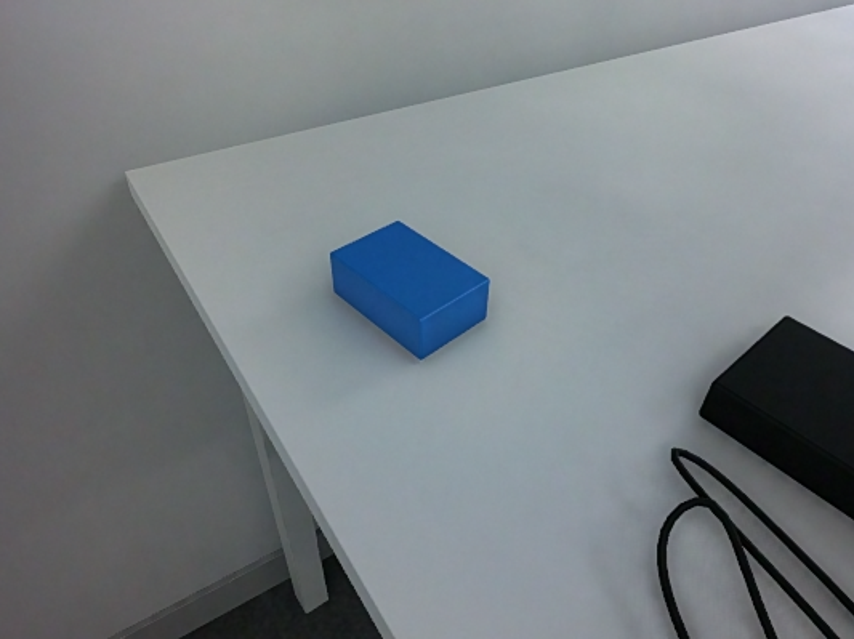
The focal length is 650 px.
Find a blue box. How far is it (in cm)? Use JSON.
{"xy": [382, 273], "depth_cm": 41.2}
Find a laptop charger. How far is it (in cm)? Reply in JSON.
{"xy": [819, 389], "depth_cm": 36.1}
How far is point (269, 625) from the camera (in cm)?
101.2
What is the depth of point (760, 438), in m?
0.354
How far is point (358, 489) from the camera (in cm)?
33.5
